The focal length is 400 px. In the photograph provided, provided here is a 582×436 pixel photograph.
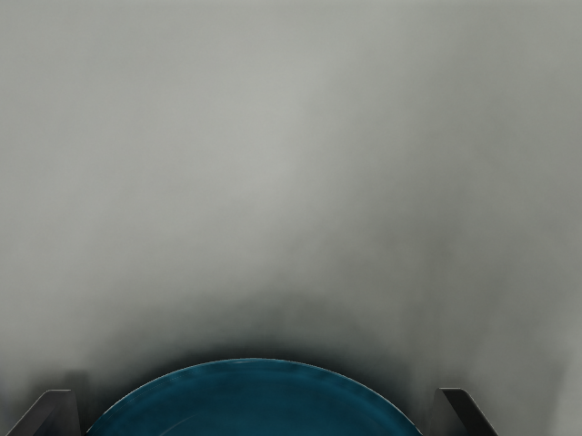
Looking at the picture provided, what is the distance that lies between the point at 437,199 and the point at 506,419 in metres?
0.063

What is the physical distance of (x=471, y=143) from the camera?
8.8cm

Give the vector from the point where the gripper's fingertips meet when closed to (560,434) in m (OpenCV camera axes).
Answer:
(0.080, 0.011, 0.000)

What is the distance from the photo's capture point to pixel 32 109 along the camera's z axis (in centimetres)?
8.2

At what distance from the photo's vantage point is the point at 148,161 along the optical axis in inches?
3.38

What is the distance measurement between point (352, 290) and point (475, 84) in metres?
0.053

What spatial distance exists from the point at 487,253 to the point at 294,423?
6.3 centimetres

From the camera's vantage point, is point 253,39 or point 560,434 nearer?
point 253,39

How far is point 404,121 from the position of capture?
0.283ft

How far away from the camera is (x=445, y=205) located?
9.1 cm

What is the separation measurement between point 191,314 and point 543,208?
85mm

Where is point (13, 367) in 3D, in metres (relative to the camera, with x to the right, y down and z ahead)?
(-0.070, 0.038, 0.097)

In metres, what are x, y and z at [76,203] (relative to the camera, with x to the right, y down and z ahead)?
(-0.048, -0.003, 0.087)

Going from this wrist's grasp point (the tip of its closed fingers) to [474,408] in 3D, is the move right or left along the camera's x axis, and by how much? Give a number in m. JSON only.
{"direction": "right", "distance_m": 0.047}

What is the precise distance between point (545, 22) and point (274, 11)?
0.055 meters

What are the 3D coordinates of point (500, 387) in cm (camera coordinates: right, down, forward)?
(5.4, 4.3, 10.3)

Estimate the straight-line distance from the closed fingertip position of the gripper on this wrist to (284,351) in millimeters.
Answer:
17

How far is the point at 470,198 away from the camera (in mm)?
91

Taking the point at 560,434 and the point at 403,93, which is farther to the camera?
the point at 560,434

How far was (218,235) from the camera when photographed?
0.297 ft

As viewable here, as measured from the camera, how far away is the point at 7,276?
0.298 ft

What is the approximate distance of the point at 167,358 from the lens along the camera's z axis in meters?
0.098

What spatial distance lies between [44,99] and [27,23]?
0.049 ft
